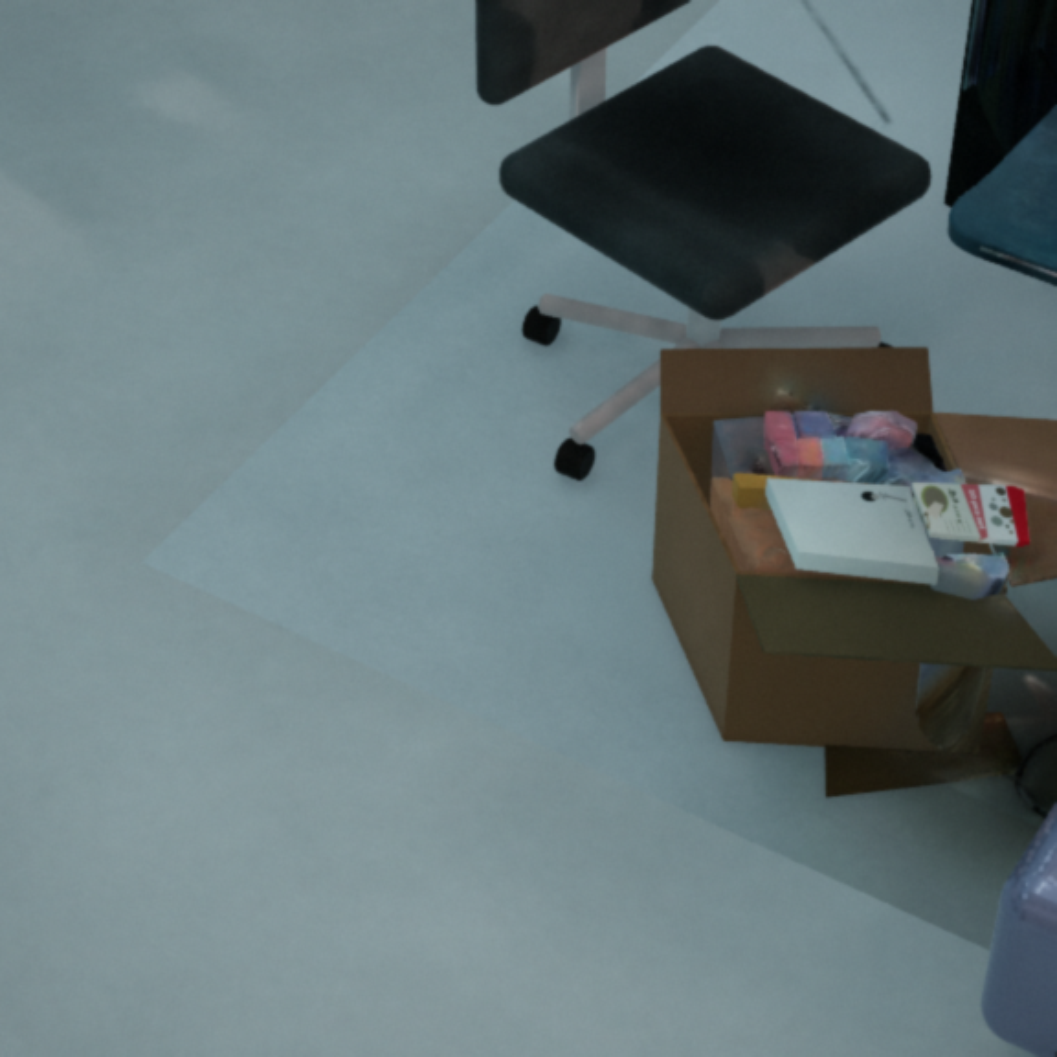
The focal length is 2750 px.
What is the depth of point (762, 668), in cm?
368.5
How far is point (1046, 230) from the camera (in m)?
3.461
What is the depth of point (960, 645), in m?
3.495
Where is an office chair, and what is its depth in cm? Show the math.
Pixel: (778, 188)
Endpoints: (499, 174), (930, 174)
Apparent span = 930 - 499 = 431 px
Real span ≈ 62.6 cm
Distance from the camera = focal length · real span / apparent span = 2750 · 62.6 / 431 = 399.4 cm
